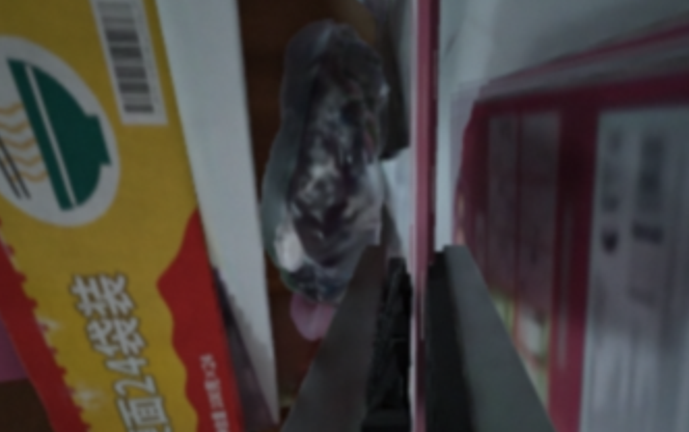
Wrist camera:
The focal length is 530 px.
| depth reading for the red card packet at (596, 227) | 16.0 centimeters |
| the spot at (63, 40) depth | 32.5 centimeters |
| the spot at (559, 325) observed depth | 18.2 centimeters |
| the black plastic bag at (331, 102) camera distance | 38.4 centimeters |
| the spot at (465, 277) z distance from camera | 7.0 centimeters |
